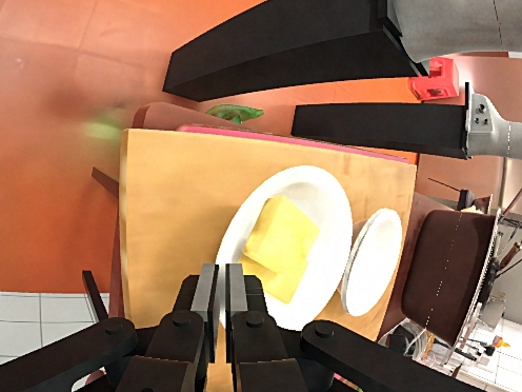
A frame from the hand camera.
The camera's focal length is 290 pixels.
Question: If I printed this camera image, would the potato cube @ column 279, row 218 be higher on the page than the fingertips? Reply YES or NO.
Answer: YES.

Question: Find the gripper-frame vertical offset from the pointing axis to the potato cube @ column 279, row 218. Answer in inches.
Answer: The gripper's vertical error to the potato cube @ column 279, row 218, expressed in its own frame, is 1.0 in up.

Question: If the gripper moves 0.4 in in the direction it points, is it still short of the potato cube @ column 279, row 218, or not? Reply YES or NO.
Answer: YES.

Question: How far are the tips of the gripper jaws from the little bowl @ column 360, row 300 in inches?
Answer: Right now, the little bowl @ column 360, row 300 is 6.9 in from the gripper tips.

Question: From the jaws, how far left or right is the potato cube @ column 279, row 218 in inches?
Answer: Seen from the wrist camera, the potato cube @ column 279, row 218 is offset from the fingertips by 1.0 in right.

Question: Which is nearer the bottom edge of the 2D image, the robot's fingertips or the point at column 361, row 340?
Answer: The point at column 361, row 340 is nearer the bottom of the 2D image than the robot's fingertips.

